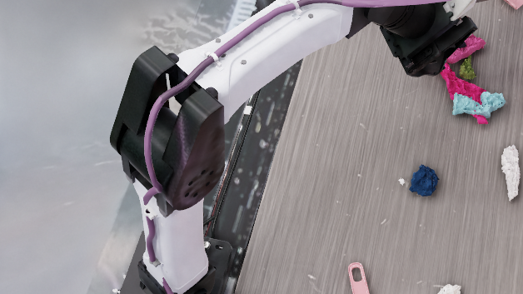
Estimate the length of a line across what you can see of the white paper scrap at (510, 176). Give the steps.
True span ≈ 7.5 cm
Edges: (508, 146), (513, 198)
Apparent span = sqrt((513 - 508)^2 + (198 - 146)^2) = 52 px
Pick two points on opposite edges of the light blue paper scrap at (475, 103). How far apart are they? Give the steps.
True span ≈ 7.0 cm
Edges: (453, 101), (502, 106)
Apparent span = sqrt((502 - 453)^2 + (106 - 101)^2) = 49 px
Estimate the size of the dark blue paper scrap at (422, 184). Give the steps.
True span ≈ 4.1 cm
Edges: (419, 194), (429, 167)
Apparent span = sqrt((429 - 419)^2 + (194 - 167)^2) = 29 px
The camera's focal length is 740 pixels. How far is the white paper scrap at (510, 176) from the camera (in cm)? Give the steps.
Depth = focal length * true span / apparent span = 740 * 7.5 / 52 = 106.7 cm
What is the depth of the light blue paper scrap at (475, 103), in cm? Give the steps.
Depth = focal length * true span / apparent span = 740 * 7.0 / 49 = 105.7 cm
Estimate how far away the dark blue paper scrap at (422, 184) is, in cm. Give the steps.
Depth = focal length * true span / apparent span = 740 * 4.1 / 29 = 104.6 cm
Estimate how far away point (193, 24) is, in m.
1.211
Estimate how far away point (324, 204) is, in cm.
104.9
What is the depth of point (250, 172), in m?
1.082
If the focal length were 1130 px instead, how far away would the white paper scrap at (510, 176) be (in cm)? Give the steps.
Depth = focal length * true span / apparent span = 1130 * 7.5 / 52 = 163.0 cm
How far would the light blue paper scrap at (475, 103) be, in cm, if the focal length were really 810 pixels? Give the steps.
Depth = focal length * true span / apparent span = 810 * 7.0 / 49 = 115.7 cm
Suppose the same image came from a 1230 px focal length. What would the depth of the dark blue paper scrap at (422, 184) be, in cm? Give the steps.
Depth = focal length * true span / apparent span = 1230 * 4.1 / 29 = 173.9 cm
